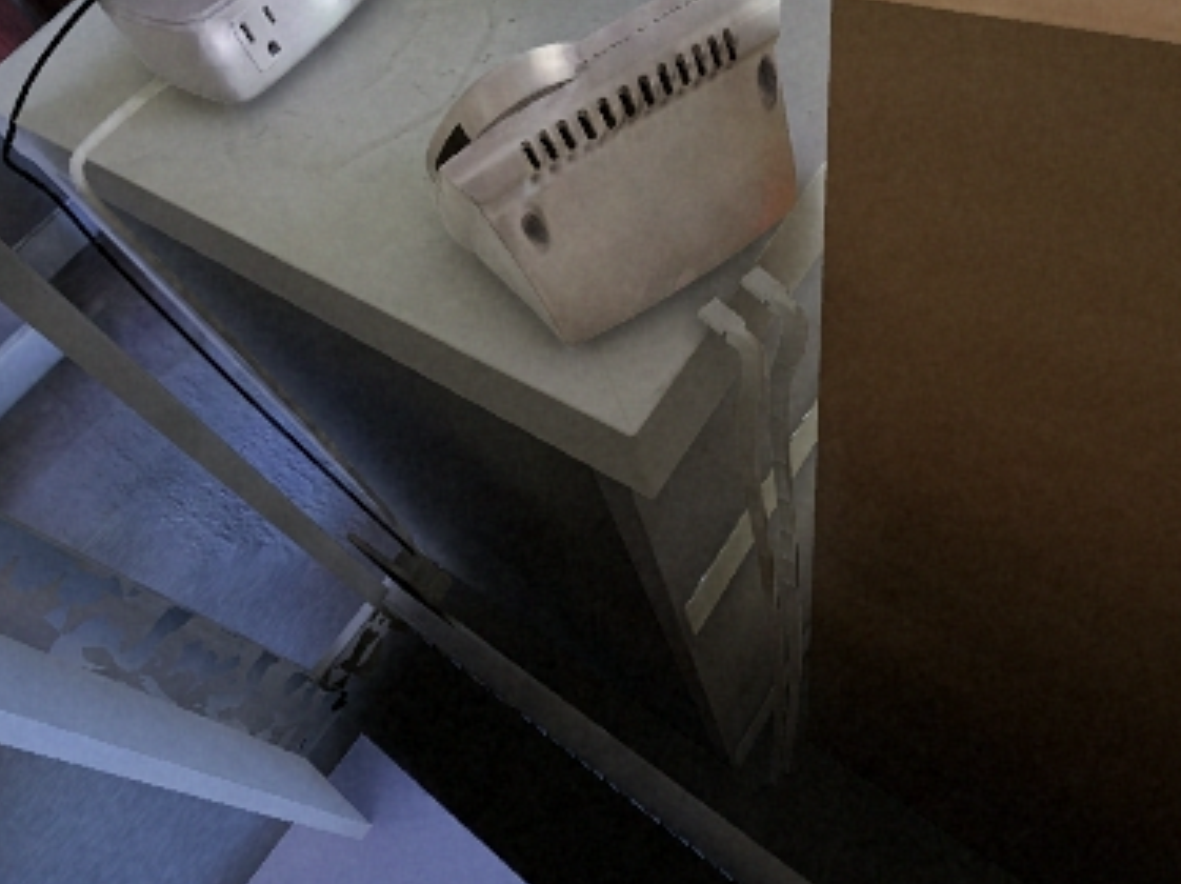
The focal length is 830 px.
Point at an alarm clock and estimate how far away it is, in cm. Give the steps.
Pixel: (702, 156)
Edges: (461, 242), (779, 83)
Apparent size = √((779 − 461)² + (242 − 83)²) = 356 px
True size ≈ 10.5 cm
Distance from the camera = focal length × true size ÷ apparent size = 830 × 10.5 ÷ 356 = 24.5 cm
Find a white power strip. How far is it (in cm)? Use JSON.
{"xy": [206, 33], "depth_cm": 34.6}
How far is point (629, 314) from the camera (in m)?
0.253
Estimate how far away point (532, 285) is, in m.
0.238
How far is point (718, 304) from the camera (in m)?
0.240
